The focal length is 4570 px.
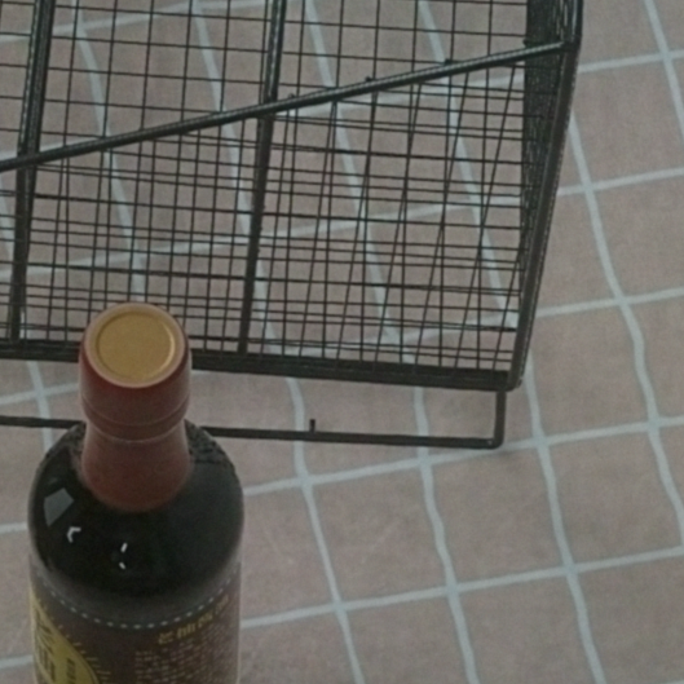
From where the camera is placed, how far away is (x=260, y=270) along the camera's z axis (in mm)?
1495

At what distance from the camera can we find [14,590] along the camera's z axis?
1432 millimetres

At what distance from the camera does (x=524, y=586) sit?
4.721ft

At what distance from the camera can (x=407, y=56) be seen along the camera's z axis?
60.67 inches

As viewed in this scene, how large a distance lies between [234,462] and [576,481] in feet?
0.358

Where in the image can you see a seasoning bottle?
(104, 537)

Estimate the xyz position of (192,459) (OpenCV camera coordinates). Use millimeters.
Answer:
(-41, 32, 1255)

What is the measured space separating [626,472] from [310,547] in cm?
10.5

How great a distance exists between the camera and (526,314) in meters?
1.390

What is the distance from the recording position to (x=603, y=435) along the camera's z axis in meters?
1.467

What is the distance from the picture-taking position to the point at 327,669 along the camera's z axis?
142.1 cm

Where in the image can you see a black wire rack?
(538, 36)

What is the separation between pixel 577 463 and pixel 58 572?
0.255m

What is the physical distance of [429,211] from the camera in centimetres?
151.0

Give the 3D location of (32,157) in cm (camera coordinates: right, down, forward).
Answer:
(-9.0, -5.4, 133.3)
